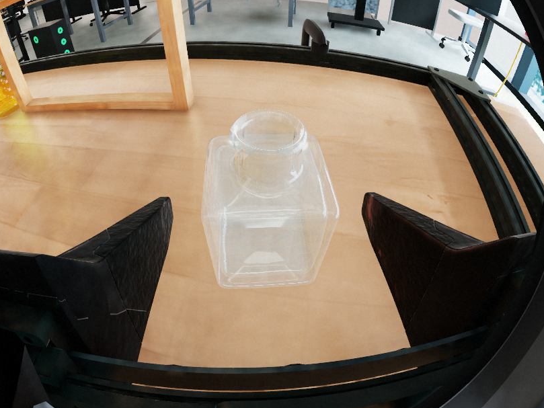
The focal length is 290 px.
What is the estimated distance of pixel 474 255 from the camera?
6.0 centimetres

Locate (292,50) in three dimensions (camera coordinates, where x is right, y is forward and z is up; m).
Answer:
(0.028, 0.321, 0.186)

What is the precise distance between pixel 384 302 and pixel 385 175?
0.102m

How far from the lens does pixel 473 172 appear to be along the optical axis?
0.734 feet

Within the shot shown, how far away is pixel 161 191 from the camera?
0.195 meters

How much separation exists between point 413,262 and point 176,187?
0.162 meters

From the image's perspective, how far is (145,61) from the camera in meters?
0.344

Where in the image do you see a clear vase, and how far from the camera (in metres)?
(273,214), 0.106 metres

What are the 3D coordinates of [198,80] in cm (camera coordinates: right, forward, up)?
(-8.1, 30.1, 13.8)

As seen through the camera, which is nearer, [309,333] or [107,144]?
[309,333]

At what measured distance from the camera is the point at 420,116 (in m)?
0.275

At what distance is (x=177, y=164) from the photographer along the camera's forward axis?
0.212m

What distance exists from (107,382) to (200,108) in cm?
25.6

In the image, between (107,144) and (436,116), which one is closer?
(107,144)

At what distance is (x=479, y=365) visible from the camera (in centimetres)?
1.2

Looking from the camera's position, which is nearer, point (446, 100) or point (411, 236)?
point (411, 236)

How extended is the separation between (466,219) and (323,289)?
129 millimetres

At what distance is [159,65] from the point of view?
0.333 meters
